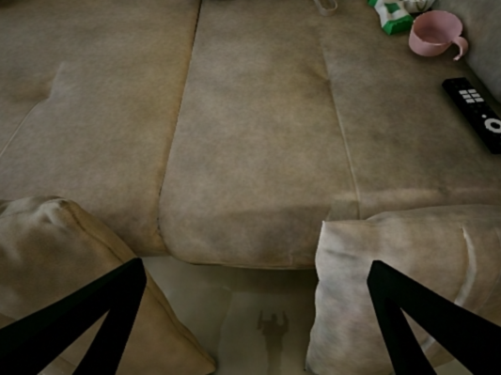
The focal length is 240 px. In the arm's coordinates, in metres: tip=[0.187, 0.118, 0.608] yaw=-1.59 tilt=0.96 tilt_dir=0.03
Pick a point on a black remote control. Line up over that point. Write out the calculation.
Black remote control: pixel (490, 132)
Going straight down, the gripper lands at: (271, 307)
Gap right in the picture ~ 0.337 m
Gap up in the picture ~ 0.225 m
Picture right, in the arm's axes = (cos(yaw), sin(yaw)) = (cos(-1.59), sin(-1.59)) = (-0.019, -1.000)
Picture up, in the arm's axes = (-sin(yaw), cos(yaw)) = (1.000, -0.019)
Move = gap right * picture right + gap up * picture up = 0.337 * (-0.019, -1.000) + 0.225 * (1.000, -0.019) = (0.219, -0.341) m
Target = tip + move = (0.187, 0.118) + (0.219, -0.341) = (0.406, -0.223) m
Length of the move = sqrt(0.219**2 + (-0.341)**2) = 0.405 m
Lined up before moving (within 0.02 m)? 0.405 >= 0.02, so no
